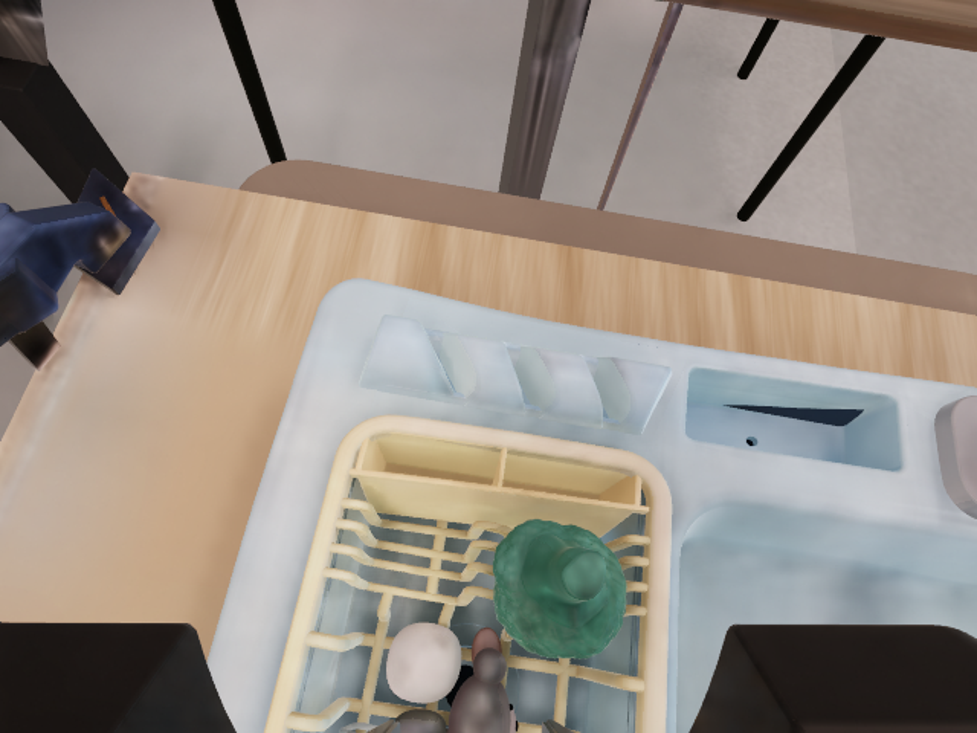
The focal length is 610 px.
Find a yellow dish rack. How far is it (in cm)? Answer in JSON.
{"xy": [473, 463], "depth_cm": 25.9}
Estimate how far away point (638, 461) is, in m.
0.24
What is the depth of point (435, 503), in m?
0.25
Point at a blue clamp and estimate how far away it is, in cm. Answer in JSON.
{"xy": [81, 235], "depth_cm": 31.1}
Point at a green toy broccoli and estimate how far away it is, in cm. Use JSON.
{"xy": [545, 565], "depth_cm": 20.4}
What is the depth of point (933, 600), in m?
0.29
